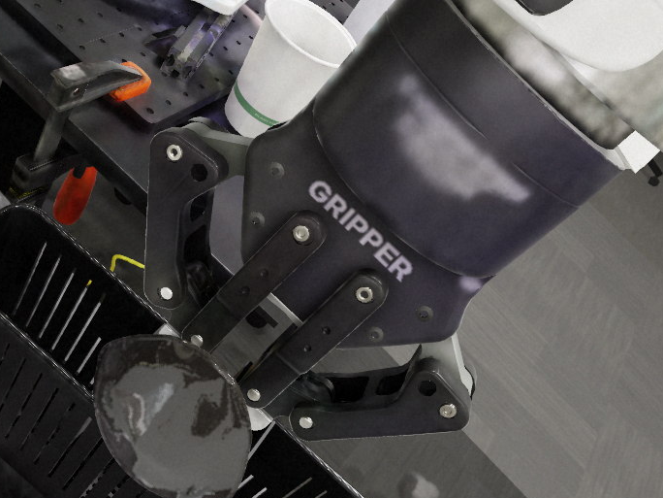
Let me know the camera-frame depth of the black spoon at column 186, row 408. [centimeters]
17.4 centimeters.

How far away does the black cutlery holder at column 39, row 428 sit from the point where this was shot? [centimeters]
34.0 centimeters.

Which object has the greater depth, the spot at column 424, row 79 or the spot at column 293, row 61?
The spot at column 293, row 61.

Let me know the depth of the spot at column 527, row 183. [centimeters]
17.5 centimeters.

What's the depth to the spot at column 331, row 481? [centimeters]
35.4 centimeters.

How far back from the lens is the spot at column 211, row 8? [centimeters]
65.8 centimeters.

